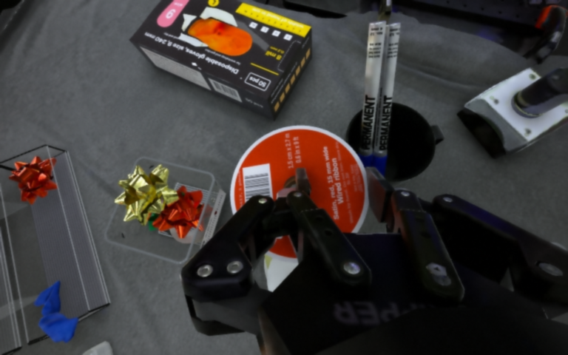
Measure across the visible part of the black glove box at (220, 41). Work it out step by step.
Physical span ≈ 25.0 cm
Opposite edges: (152, 11), (300, 77)
Span in the image = √((300 − 152)² + (77 − 11)²) = 162 px
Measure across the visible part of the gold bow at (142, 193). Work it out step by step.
Physical span ≈ 6.2 cm
Opposite edges: (126, 206), (168, 174)
Span in the image = √((168 − 126)² + (206 − 174)²) = 53 px
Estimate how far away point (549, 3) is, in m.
0.35
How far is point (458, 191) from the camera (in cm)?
30.7
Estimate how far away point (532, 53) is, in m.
0.32
